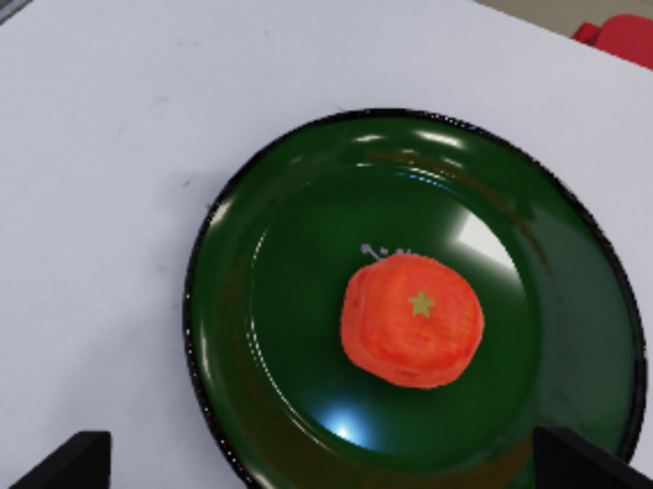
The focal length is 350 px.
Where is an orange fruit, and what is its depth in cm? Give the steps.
Location: (386, 321)
Opposite edges: (347, 288), (475, 352)
Size in pixels = √((475 - 347)² + (352 - 288)²) = 143 px
Real size ≈ 6.5 cm
Depth = focal length × real size / size in pixels = 350 × 6.5 / 143 = 15.9 cm
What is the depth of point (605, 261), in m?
0.18
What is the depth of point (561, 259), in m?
0.19
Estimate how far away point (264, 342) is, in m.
0.19
